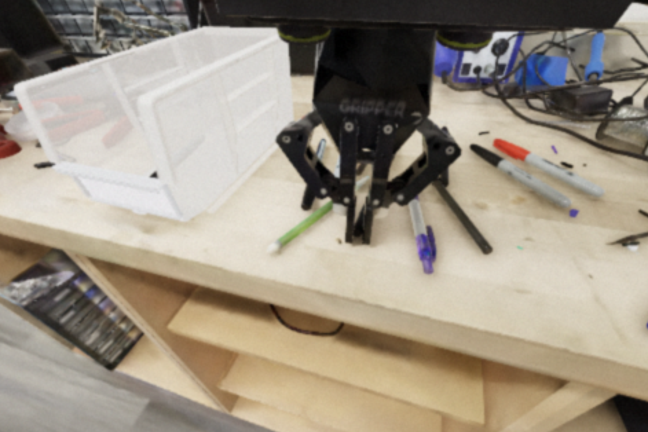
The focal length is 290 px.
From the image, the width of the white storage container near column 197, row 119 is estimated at twenty-eight centimetres.
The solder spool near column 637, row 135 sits thirty-four centimetres from the camera.
